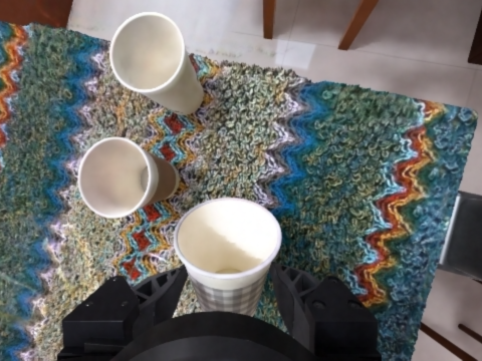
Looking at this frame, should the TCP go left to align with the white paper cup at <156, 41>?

Yes.

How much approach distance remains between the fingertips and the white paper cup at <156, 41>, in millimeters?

Around 53 mm forward.

